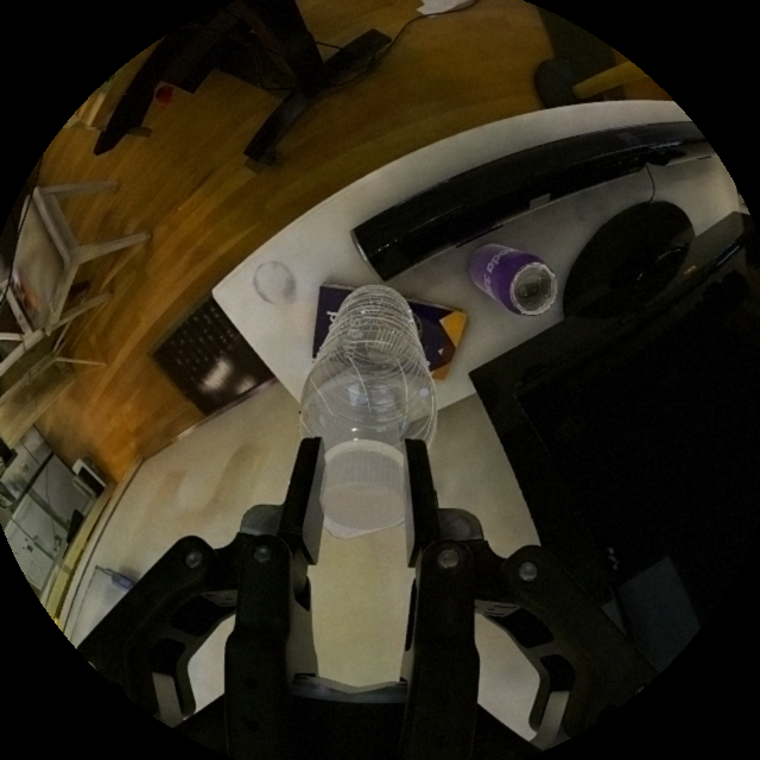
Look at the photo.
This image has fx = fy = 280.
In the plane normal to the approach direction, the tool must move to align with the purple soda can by 5 inches right and 1 inch up.
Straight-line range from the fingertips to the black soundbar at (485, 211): 10 inches.
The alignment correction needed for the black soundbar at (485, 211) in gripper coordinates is 4 inches right and 4 inches up.
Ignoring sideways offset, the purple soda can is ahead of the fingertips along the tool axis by 7 inches.
